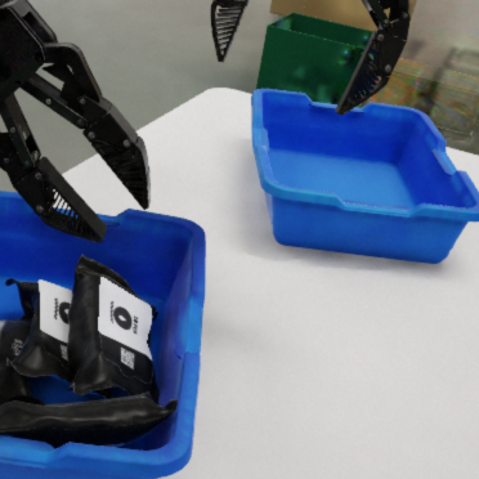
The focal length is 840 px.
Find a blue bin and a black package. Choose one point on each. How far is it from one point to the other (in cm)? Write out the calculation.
Blue bin: pixel (395, 191), depth ≈ 106.9 cm
Black package: pixel (125, 319), depth ≈ 67.0 cm
Offset across the image ≈ 35.2 cm
Depth offset = 106.9 - 67.0 = 39.9 cm
Straight-line distance = √(offset across the image² + depth offset²) = √(35.2² + 39.9²) = 53.2 cm
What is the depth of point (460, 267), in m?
0.92
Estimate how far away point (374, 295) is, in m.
0.84
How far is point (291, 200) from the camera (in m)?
0.85
